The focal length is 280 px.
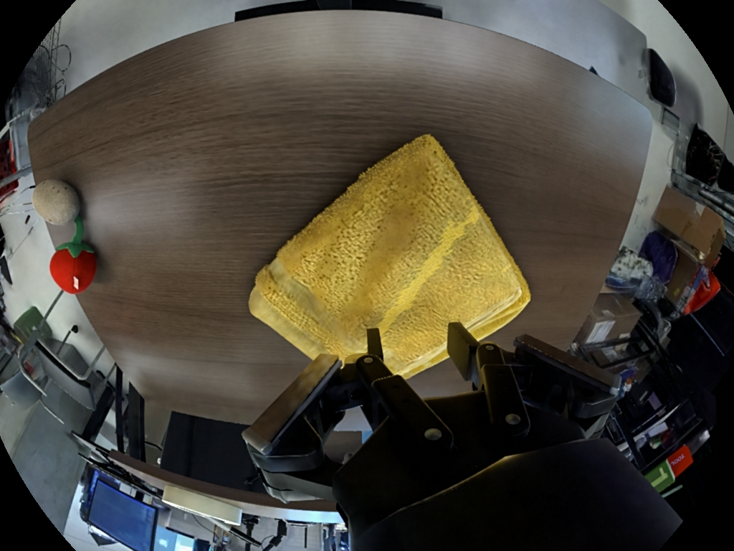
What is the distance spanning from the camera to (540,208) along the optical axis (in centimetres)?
18.2

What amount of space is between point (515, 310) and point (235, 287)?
0.240 m

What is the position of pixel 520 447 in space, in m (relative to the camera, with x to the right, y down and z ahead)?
(0.045, 0.051, 0.062)

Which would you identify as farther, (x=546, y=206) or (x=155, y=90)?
(x=546, y=206)

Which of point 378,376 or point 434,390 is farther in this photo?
point 434,390

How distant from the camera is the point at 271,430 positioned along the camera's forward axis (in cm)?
7.0

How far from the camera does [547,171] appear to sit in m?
0.165

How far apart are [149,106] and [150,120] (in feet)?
0.036

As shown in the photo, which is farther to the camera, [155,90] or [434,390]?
[434,390]

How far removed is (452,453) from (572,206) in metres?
0.216

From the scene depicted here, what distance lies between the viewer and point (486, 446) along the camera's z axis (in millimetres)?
65

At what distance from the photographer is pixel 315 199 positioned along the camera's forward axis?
6.86 inches

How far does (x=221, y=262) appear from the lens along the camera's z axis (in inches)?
7.71

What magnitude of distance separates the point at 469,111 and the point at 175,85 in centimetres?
19.4

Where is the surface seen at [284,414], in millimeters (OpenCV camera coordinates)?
(-26, 45, 79)

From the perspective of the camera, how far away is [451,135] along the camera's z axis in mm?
154

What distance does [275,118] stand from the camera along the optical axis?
0.143 m
